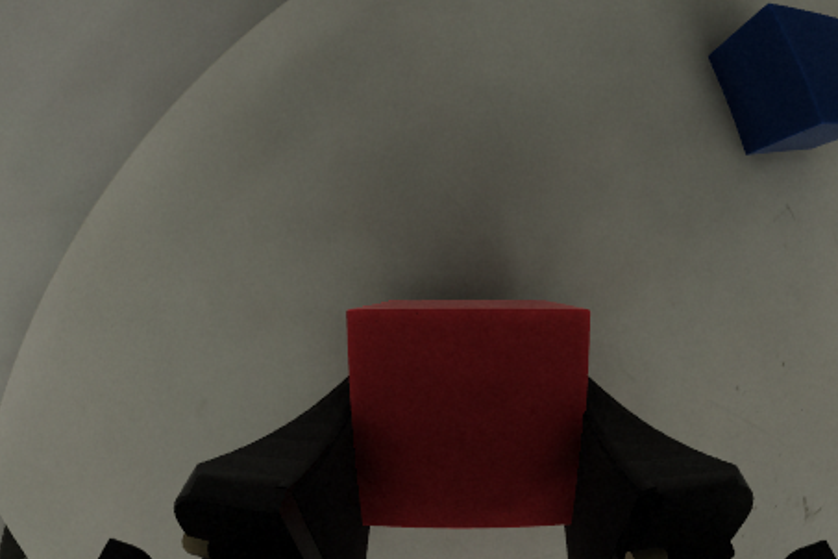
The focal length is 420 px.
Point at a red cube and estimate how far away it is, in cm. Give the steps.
Position in the image: (496, 430)
Opposite edges: (351, 414), (582, 414)
Span in the image = 582 - 351 = 231 px
Real span ≈ 4.9 cm
Depth = focal length * real span / span in the image = 420 * 4.9 / 231 = 8.9 cm
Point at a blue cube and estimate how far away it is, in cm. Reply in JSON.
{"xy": [805, 76], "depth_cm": 9.0}
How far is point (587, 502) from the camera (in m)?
0.078
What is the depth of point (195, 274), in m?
0.146
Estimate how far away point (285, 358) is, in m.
0.151
